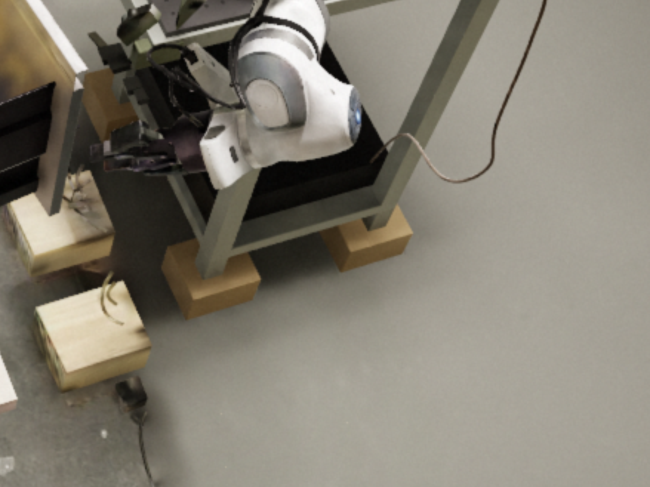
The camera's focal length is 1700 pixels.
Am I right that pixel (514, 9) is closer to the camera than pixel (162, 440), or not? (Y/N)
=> N
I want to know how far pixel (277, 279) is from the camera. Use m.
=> About 3.25 m
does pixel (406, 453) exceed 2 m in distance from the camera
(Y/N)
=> Y
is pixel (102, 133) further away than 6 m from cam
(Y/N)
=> N
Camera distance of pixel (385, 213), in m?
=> About 3.22 m
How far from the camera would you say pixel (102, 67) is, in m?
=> About 3.41 m
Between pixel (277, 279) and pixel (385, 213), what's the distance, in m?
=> About 0.24 m
